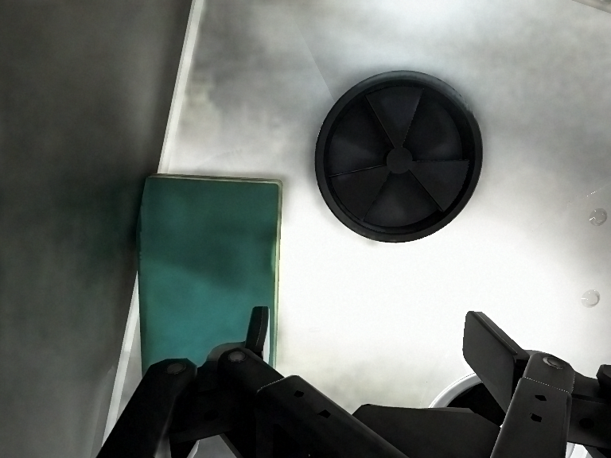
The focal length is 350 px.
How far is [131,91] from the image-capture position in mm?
144

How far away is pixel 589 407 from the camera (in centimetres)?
10.4

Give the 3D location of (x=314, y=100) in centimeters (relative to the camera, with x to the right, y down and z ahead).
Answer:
(0.5, -7.0, 19.2)

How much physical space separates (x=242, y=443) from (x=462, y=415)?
6.3 centimetres

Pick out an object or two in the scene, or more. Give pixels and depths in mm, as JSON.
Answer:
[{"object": "black sink strainer", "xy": [395, 169], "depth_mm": 189}]

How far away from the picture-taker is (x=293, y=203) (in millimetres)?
202

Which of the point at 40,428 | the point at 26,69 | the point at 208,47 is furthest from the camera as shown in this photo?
the point at 208,47

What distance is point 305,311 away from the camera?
0.706ft

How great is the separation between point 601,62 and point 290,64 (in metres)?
0.169

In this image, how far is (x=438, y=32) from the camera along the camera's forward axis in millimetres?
187

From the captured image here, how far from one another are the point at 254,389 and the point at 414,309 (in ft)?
0.488

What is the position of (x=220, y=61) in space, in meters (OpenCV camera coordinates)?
(-0.045, -0.088, 0.186)

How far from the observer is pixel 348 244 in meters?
0.209

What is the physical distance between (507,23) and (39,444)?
297mm

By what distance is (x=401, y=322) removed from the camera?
220 mm

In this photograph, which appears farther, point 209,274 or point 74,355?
point 209,274

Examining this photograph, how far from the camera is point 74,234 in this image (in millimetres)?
131

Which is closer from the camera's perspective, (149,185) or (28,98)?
(28,98)
